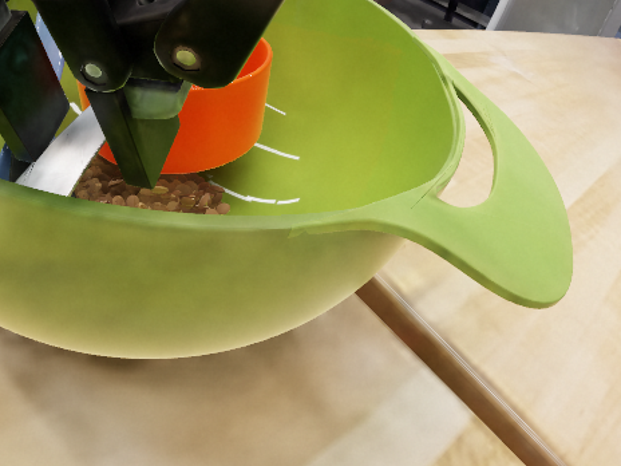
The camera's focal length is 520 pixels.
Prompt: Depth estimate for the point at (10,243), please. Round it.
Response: About 7 cm.

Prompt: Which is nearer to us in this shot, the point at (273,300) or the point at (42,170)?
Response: The point at (273,300).

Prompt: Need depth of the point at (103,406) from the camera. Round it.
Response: About 14 cm.

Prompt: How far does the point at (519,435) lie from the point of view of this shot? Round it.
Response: About 18 cm.

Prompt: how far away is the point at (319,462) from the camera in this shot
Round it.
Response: About 15 cm.

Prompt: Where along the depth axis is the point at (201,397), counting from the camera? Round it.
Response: About 15 cm.

